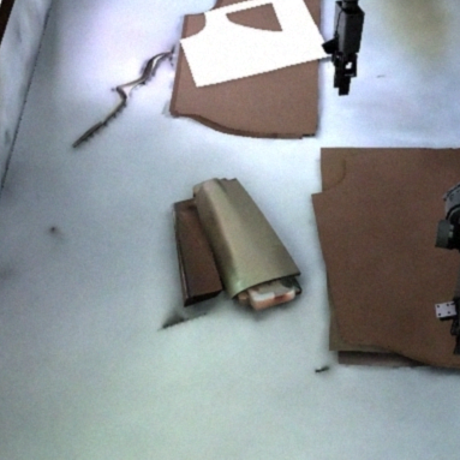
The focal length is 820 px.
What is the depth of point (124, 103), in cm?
221.4
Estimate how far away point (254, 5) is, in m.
2.374
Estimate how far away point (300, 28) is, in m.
2.278
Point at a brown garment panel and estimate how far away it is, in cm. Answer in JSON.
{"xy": [332, 174], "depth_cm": 193.3}
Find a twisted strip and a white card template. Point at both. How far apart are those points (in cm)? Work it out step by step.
Twisted strip: pixel (120, 102), depth ≈ 222.0 cm
White card template: pixel (266, 53), depth ≈ 223.8 cm
Gap in the image plane ≈ 42.1 cm
Depth gap = 223.8 - 222.0 = 1.8 cm
Distance = √(gap in the image plane² + depth gap²) = √(42.1² + 1.8²) = 42.1 cm
